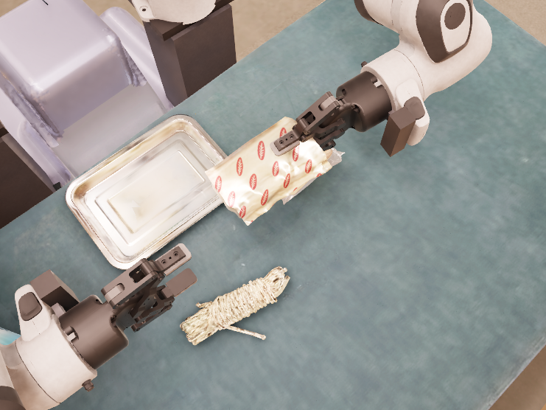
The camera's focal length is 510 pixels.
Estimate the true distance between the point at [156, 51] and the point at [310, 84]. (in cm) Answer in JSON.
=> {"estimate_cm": 40.6}
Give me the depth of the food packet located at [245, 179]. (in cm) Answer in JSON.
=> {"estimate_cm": 67.6}
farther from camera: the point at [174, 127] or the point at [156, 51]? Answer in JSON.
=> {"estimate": "point at [156, 51]"}
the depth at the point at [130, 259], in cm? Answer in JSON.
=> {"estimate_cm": 79.8}
